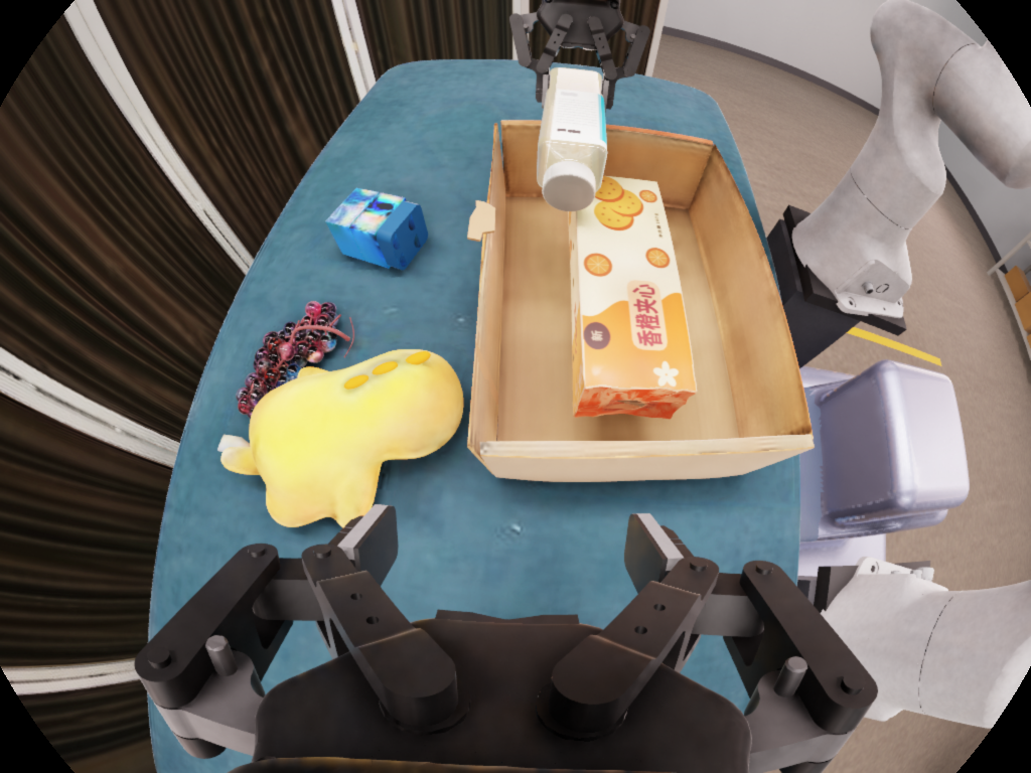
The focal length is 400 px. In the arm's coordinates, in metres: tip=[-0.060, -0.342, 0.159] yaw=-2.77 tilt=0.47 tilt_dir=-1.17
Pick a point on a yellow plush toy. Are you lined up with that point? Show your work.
Yellow plush toy: at (414, 395)
Spot straight below the gripper: (515, 535)
Error right in the image ≈ -0.078 m
Error up in the image ≈ 0.096 m
Image right, in the arm's axes = (cos(yaw), sin(yaw)) = (cos(-2.77), sin(-2.77)) = (-0.932, -0.363)
Image up, in the arm's axes = (-sin(yaw), cos(yaw)) = (0.363, -0.932)
Move = error right · image right + error up · image up = -0.078 · (-0.932, -0.363) + 0.096 · (0.363, -0.932) = (0.108, -0.061) m
New position = tip + move = (-0.060, -0.342) + (0.108, -0.061) = (0.048, -0.403) m
Length of the move = √(0.108² + (-0.061)²) = 0.124 m
Lined up (within 0.02 m)? 0.124 ≥ 0.02, so no
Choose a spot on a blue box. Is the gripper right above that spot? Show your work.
Blue box: at (370, 227)
Spot straight below the gripper: (515, 535)
Error right in the image ≈ -0.165 m
Error up in the image ≈ 0.292 m
Image right, in the arm's axes = (cos(yaw), sin(yaw)) = (cos(-2.77), sin(-2.77)) = (-0.932, -0.363)
Image up, in the arm's axes = (-sin(yaw), cos(yaw)) = (0.363, -0.932)
Move = error right · image right + error up · image up = -0.165 · (-0.932, -0.363) + 0.292 · (0.363, -0.932) = (0.260, -0.212) m
New position = tip + move = (-0.060, -0.342) + (0.260, -0.212) = (0.200, -0.554) m
Length of the move = √(0.260² + (-0.212)²) = 0.335 m
Lined up (within 0.02 m)? 0.335 ≥ 0.02, so no
